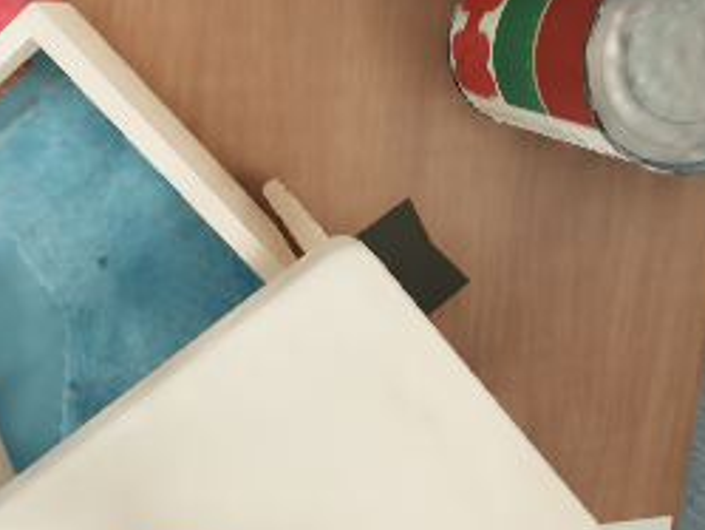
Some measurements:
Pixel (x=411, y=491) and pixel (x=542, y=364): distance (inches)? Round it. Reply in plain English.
The 3D distance between pixel (x=411, y=491) and pixel (x=542, y=364) comes to 6 inches.

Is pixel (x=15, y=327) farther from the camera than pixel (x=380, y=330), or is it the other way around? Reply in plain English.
Seen from the camera, of pixel (x=15, y=327) and pixel (x=380, y=330) the further one is pixel (x=15, y=327).

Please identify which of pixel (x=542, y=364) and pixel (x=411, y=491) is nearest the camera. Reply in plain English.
Measured from the camera, the closer of pixel (x=542, y=364) and pixel (x=411, y=491) is pixel (x=411, y=491).

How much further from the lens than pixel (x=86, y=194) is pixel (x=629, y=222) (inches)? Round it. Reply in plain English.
The extra depth of pixel (x=629, y=222) over pixel (x=86, y=194) is 4 inches.

